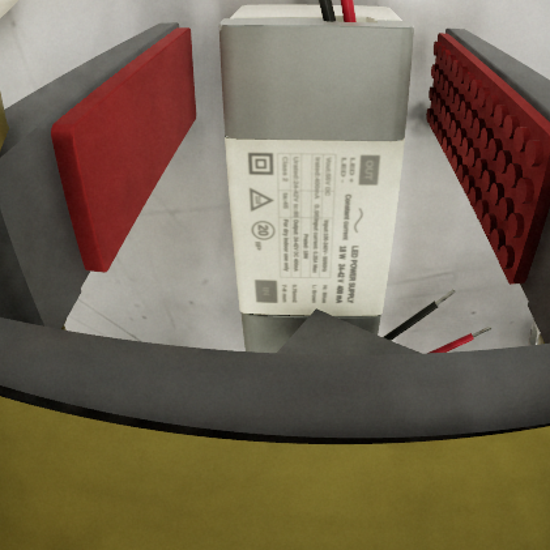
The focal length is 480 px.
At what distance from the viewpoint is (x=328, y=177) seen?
104 mm

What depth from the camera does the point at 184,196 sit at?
0.14 meters

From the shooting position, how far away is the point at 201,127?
128mm

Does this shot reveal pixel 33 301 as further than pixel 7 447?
Yes

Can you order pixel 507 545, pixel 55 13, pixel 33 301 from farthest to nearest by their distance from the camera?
pixel 55 13 > pixel 33 301 > pixel 507 545

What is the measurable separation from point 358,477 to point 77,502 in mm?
11

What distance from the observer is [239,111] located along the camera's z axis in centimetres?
9.4

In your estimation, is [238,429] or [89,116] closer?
[238,429]

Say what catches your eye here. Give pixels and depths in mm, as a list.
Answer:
- gray clip-on cover (355, 75): 87 mm
- white module (299, 226): 114 mm

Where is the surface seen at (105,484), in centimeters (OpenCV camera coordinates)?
(-0.7, 0.9, 1.8)

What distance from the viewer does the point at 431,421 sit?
21 millimetres

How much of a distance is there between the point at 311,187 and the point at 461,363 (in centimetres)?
8.7

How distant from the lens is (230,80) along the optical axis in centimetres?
9.0

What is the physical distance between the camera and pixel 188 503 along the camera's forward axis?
17 millimetres

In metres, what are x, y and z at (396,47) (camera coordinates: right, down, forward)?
(0.024, -0.043, 0.083)

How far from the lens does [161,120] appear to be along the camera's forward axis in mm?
79

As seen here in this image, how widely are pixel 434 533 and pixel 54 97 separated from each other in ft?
0.20

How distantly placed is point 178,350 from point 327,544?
0.040 ft
